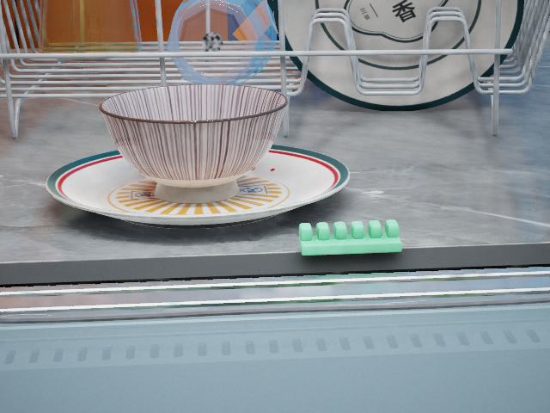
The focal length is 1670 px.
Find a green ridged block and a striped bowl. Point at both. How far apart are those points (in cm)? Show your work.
Green ridged block: pixel (377, 241), depth ≈ 89.3 cm
Striped bowl: pixel (192, 121), depth ≈ 92.8 cm
Gap in the image plane ≈ 12.1 cm
Depth gap = 92.8 - 89.3 = 3.5 cm
Total distance = √(gap in the image plane² + depth gap²) = √(12.1² + 3.5²) = 12.6 cm
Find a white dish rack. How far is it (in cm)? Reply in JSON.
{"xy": [533, 10], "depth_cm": 125.7}
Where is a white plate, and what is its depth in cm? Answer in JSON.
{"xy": [265, 196], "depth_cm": 98.4}
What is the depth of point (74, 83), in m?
1.243
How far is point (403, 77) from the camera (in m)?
1.247
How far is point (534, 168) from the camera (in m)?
1.071
